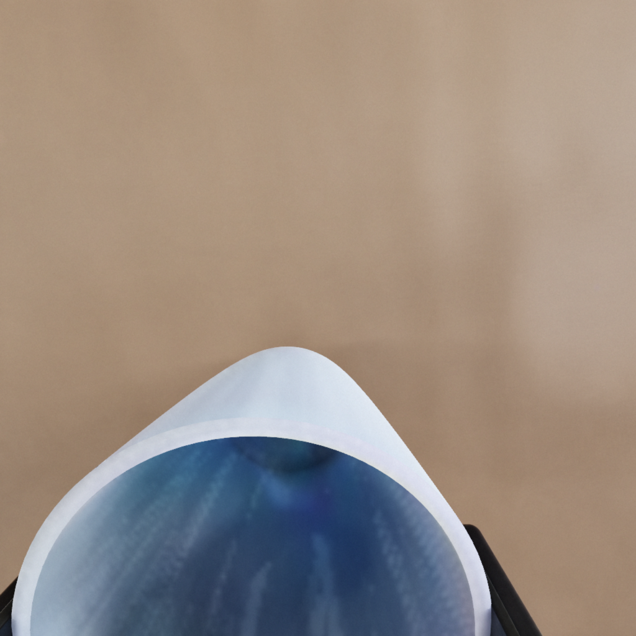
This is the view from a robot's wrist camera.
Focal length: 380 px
The photo places pixel column 168, row 3 at a depth of 7 in.
Along the camera's viewing axis, pixel column 567, row 497 is 9 in out.
From the look of it, pixel column 118, row 10 is 7 in from the camera.
The distance between the lens and pixel column 20, row 38 is 7 in.
The 3D distance between pixel column 153, row 60 and pixel column 567, row 497 comes to 13 in.
